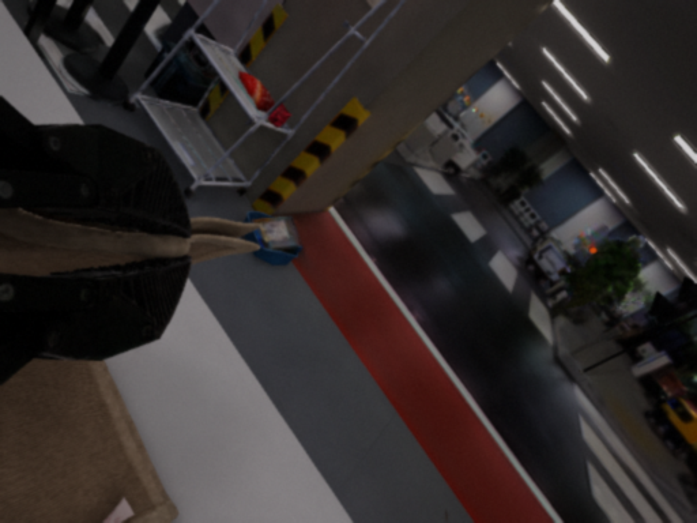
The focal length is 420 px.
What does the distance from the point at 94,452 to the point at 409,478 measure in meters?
1.824

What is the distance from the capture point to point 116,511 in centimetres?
27.4

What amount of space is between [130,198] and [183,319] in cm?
34.1

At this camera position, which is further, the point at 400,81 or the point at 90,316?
the point at 400,81

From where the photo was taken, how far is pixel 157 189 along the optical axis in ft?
0.516

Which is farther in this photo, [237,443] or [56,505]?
[237,443]

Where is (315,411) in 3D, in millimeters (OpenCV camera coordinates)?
(-134, 604, 1692)

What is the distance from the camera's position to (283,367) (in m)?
1.716

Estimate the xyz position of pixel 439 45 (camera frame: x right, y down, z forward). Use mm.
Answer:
(402, -959, 1871)

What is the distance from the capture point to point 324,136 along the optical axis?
205.2cm

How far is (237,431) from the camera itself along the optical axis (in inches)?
16.51

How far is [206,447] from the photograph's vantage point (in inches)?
15.16

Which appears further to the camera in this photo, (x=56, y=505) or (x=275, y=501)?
(x=275, y=501)

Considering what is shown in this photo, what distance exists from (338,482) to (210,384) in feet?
4.352

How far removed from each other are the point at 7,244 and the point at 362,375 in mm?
2025

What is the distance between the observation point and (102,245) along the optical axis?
174mm

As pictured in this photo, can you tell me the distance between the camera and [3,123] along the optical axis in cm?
9.6
